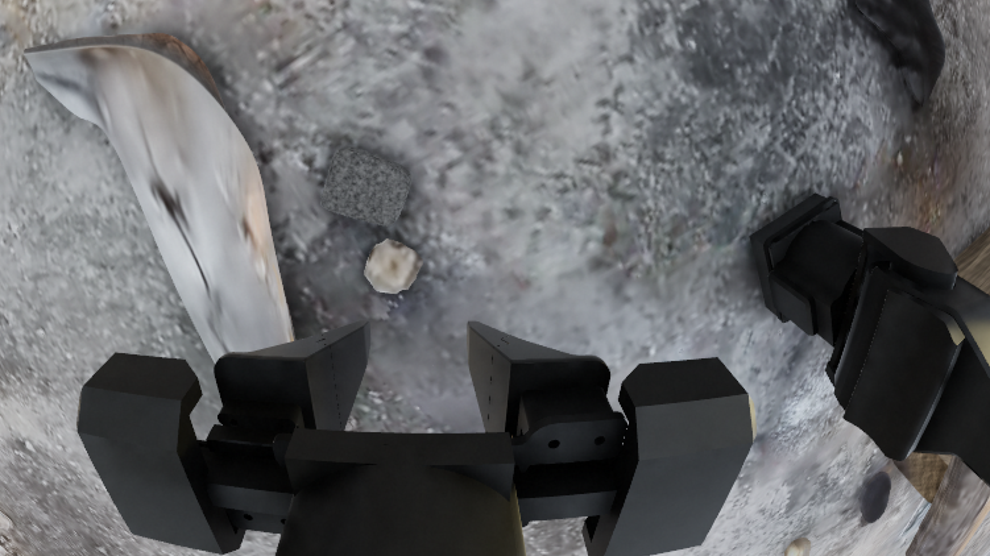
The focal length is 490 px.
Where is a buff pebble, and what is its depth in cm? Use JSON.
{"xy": [385, 262], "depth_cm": 26.1}
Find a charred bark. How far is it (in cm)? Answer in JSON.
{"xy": [919, 57], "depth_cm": 20.2}
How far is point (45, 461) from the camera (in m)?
0.340
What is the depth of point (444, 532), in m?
0.078
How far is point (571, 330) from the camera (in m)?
0.286
